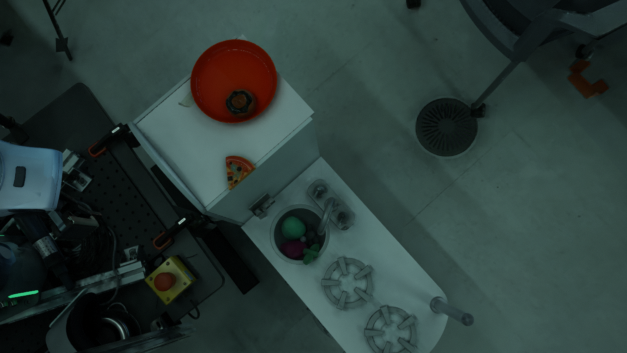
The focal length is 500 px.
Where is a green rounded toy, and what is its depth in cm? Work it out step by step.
Pixel: (290, 224)
Opposite edges: (284, 219), (301, 236)
Size in pixels = √((301 - 284)² + (236 - 219)²) = 24 px
Real size ≈ 6.6 cm
Distance from the camera = focal length × real size / size in pixels = 500 × 6.6 / 24 = 137.5 cm
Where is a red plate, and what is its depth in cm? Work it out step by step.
Pixel: (236, 64)
Opposite edges: (194, 100), (272, 61)
Size in pixels = √((272 - 194)² + (100 - 61)²) = 87 px
Real size ≈ 18.2 cm
Distance from the camera = focal length × real size / size in pixels = 500 × 18.2 / 87 = 104.6 cm
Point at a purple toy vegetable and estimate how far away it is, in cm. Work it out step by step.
Pixel: (298, 246)
Opposite edges: (281, 249), (318, 255)
Size in pixels = √((318 - 281)² + (255 - 249)²) = 37 px
Real size ≈ 10.7 cm
Distance from the camera = focal length × real size / size in pixels = 500 × 10.7 / 37 = 144.6 cm
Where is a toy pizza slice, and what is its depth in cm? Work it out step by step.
Pixel: (233, 168)
Opposite edges: (225, 159), (243, 179)
Size in pixels = √((243 - 225)² + (179 - 159)²) = 27 px
Real size ≈ 5.6 cm
Distance from the camera = focal length × real size / size in pixels = 500 × 5.6 / 27 = 103.7 cm
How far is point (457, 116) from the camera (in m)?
1.850
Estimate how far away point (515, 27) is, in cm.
140.3
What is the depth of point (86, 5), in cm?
202.0
